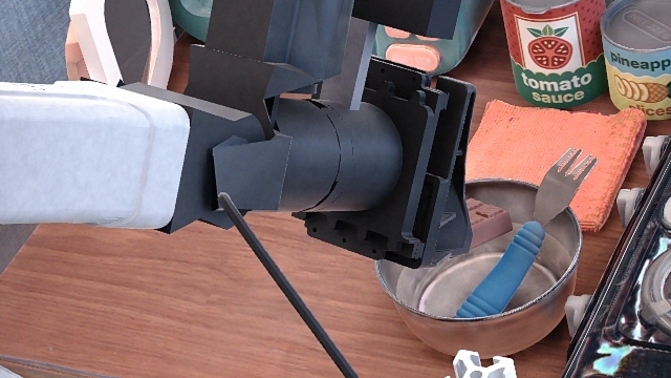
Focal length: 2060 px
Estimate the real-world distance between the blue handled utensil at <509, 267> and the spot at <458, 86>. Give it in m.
0.15
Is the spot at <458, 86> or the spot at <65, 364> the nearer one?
spot at <458, 86>
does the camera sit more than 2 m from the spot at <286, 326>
Nope.
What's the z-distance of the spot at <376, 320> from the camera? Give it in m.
1.21
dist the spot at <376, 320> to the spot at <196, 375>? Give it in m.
0.11
